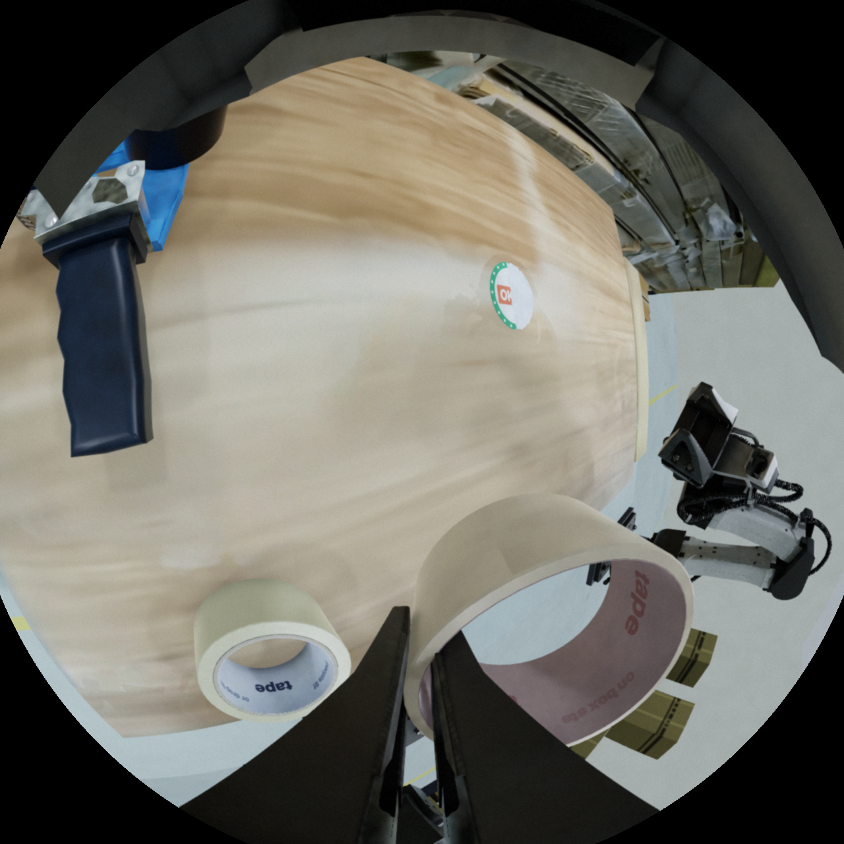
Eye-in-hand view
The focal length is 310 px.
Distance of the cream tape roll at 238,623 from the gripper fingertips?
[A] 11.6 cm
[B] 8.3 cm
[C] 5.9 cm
A
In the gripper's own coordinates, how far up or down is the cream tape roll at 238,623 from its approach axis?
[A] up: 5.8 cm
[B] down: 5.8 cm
B
